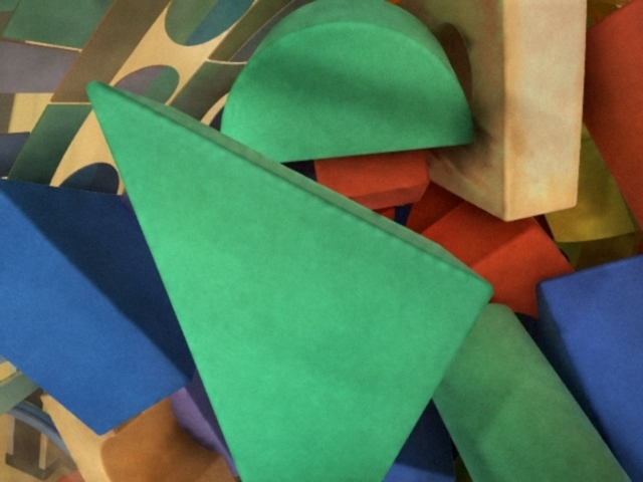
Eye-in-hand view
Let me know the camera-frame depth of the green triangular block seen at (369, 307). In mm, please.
76 mm.
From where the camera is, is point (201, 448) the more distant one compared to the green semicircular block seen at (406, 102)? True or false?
True.
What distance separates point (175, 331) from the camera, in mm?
138 mm.
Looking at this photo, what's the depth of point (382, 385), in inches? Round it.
3 in.
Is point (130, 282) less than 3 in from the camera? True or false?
False.
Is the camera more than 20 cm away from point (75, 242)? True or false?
False.
